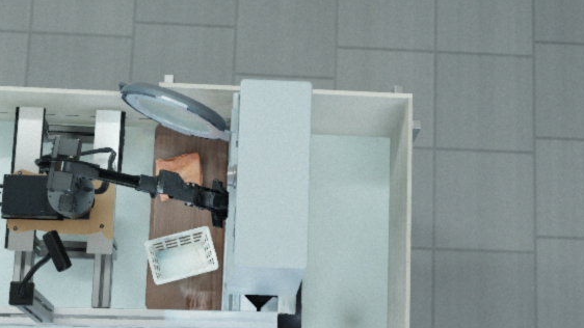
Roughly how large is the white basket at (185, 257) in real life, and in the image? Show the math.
Actual size ≈ 14.6 cm
Edges: (149, 263), (213, 247)
Apparent size = √((213 - 149)² + (263 - 247)²) = 66 px
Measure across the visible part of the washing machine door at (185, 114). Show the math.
Actual size ≈ 25.1 cm
Edges: (119, 88), (229, 132)
Apparent size = √((229 - 119)² + (132 - 88)²) = 118 px
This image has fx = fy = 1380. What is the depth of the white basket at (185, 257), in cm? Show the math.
Depth = focal length × actual size / apparent size = 1380 × 14.6 / 66 = 305.3 cm
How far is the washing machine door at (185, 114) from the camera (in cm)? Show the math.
Depth = focal length × actual size / apparent size = 1380 × 25.1 / 118 = 293.5 cm
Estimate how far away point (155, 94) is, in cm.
286.2
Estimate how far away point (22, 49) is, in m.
4.09
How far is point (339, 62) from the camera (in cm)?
417.2
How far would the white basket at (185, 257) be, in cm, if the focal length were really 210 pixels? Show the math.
Depth = focal length × actual size / apparent size = 210 × 14.6 / 66 = 46.5 cm
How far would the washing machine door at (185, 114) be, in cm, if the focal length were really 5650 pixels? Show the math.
Depth = focal length × actual size / apparent size = 5650 × 25.1 / 118 = 1201.8 cm
